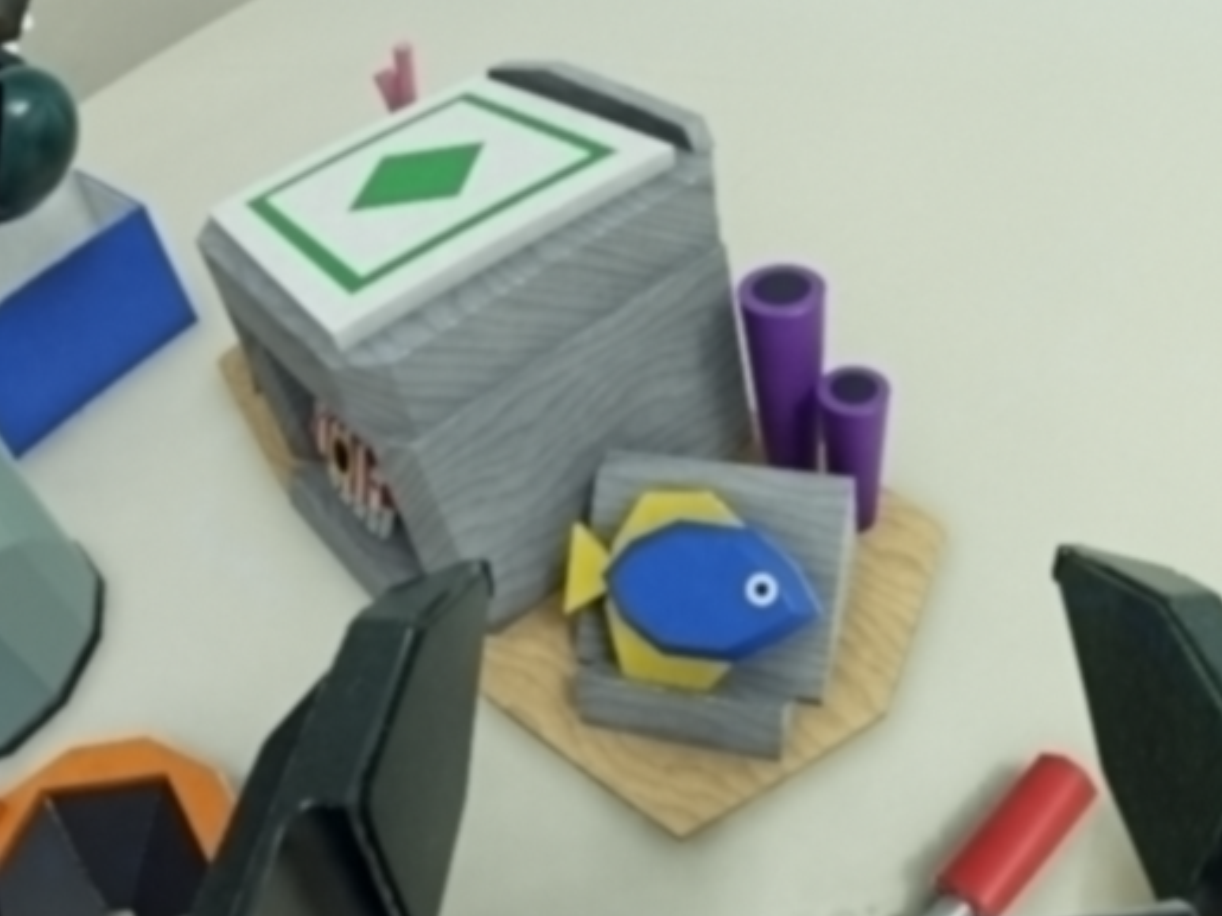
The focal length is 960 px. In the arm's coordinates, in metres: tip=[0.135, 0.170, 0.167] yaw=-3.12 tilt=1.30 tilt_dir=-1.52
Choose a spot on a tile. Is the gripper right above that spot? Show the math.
Tile: pixel (454, 155)
Spot straight below the gripper: (800, 882)
Gap right in the image: about -0.082 m
Gap up in the image: about 0.170 m
Image right, in the arm's axes = (cos(yaw), sin(yaw)) = (cos(-3.12), sin(-3.12)) = (-1.000, -0.022)
Image up, in the arm's axes = (-sin(yaw), cos(yaw)) = (0.022, -1.000)
Move = gap right * image right + gap up * image up = -0.082 * (-1.000, -0.022) + 0.170 * (0.022, -1.000) = (0.086, -0.168) m
Goal = tip + move = (0.135, 0.170) + (0.086, -0.168) = (0.221, 0.002) m
Length of the move = sqrt(0.086^2 + (-0.168)^2) = 0.189 m
Lined up (within 0.02 m)? 0.189 >= 0.02, so no
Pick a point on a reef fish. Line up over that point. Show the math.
Reef fish: pixel (698, 606)
Spot straight below the gripper: (800, 882)
Gap right in the image: about -0.020 m
Gap up in the image: about 0.058 m
Image right, in the arm's axes = (cos(yaw), sin(yaw)) = (cos(-3.12), sin(-3.12)) = (-1.000, -0.022)
Image up, in the arm's axes = (-sin(yaw), cos(yaw)) = (0.022, -1.000)
Move = gap right * image right + gap up * image up = -0.020 * (-1.000, -0.022) + 0.058 * (0.022, -1.000) = (0.021, -0.058) m
Goal = tip + move = (0.135, 0.170) + (0.021, -0.058) = (0.156, 0.112) m
Length of the move = sqrt(0.021^2 + (-0.058)^2) = 0.062 m
Lined up before moving (within 0.02 m)? 0.062 >= 0.02, so no
